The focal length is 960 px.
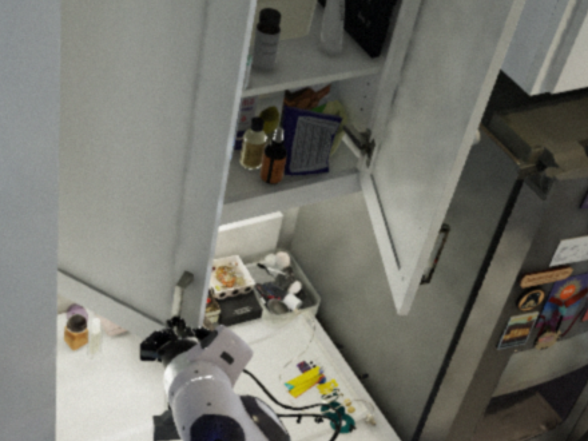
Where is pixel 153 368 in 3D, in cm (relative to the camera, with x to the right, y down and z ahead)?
(-32.8, 34.3, 223.2)

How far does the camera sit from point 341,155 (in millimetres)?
2068

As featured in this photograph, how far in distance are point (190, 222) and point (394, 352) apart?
90.7 cm

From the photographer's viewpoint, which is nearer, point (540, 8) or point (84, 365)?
point (540, 8)

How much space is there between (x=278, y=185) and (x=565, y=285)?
1.927 feet

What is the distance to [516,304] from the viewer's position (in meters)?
1.80

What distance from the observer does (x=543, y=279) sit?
1.77m

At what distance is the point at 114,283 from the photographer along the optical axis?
1.58 metres

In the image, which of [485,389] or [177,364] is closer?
[177,364]

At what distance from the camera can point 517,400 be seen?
7.673ft

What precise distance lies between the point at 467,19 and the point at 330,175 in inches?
22.69

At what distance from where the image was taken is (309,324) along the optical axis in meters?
2.42

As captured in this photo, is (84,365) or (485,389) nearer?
(485,389)

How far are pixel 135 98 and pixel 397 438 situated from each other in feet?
3.92

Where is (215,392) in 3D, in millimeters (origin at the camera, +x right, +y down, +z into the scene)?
(-100, 219, 1227)

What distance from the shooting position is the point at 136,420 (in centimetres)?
211.8

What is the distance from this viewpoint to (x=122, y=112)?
1357mm
